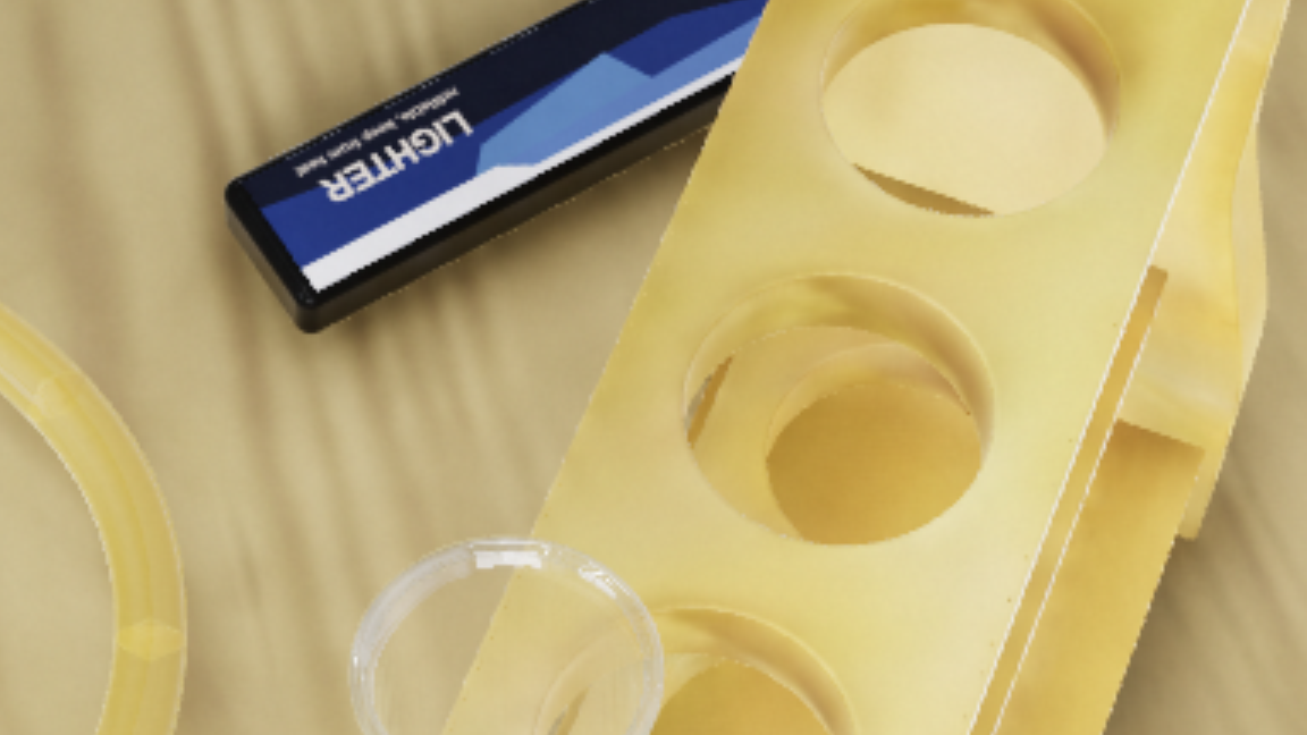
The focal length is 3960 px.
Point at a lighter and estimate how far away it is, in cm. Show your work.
Location: (447, 137)
Edge pixels: (490, 45), (570, 200)
Size in pixels = sqrt((570 - 490)^2 + (200 - 45)^2) = 174 px
Actual size: about 2.3 cm
Distance from the camera = focal length * actual size / size in pixels = 3960 * 2.3 / 174 = 52.3 cm
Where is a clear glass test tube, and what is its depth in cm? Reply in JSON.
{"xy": [542, 685], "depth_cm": 29.0}
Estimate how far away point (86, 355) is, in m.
0.506
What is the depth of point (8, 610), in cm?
49.0
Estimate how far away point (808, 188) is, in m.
0.365
